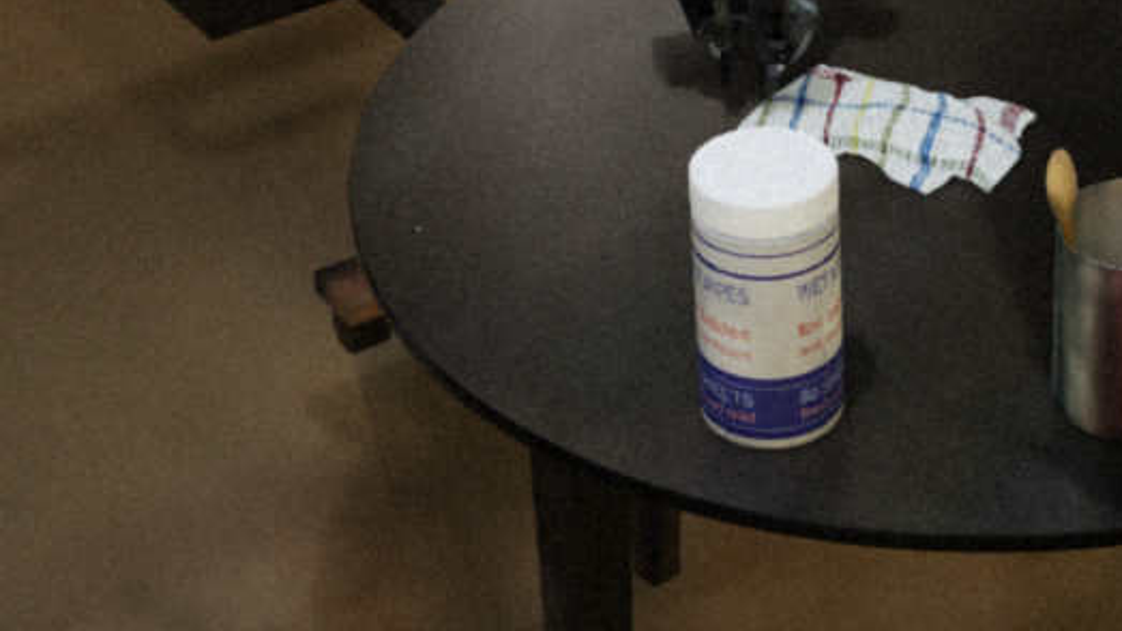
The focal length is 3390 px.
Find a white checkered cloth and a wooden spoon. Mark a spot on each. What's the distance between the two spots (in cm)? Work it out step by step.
White checkered cloth: at (985, 147), depth ≈ 280.9 cm
Wooden spoon: at (1060, 207), depth ≈ 243.9 cm
Difference across the image ≈ 5.8 cm
Depth difference = 280.9 - 243.9 = 37.0 cm
Straight-line distance = √(difference across the image² + depth difference²) = √(5.8² + 37.0²) = 37.5 cm
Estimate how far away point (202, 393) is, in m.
3.878
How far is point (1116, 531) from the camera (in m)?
2.413
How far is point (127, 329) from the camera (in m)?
3.991
